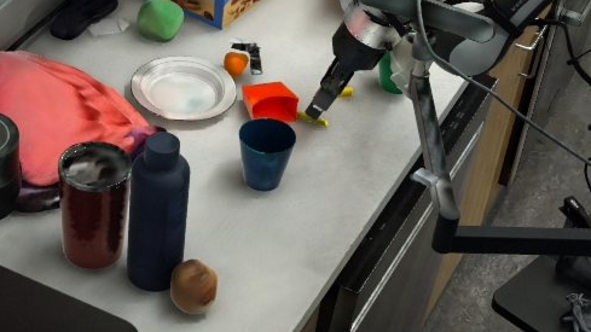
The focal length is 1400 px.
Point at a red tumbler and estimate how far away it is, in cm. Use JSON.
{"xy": [91, 237], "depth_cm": 175.6}
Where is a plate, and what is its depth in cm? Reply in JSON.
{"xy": [157, 82], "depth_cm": 211.6}
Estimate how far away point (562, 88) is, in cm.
341.7
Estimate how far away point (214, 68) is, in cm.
213.5
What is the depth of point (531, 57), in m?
2.93
